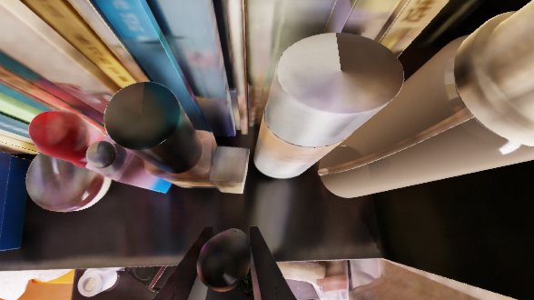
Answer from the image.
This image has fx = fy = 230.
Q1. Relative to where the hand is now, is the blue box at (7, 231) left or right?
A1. Left

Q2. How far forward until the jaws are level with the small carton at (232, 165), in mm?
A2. Around 9 millimetres

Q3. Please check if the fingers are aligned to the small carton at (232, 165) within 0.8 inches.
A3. No

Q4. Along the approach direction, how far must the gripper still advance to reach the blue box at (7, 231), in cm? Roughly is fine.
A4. Around 2 centimetres

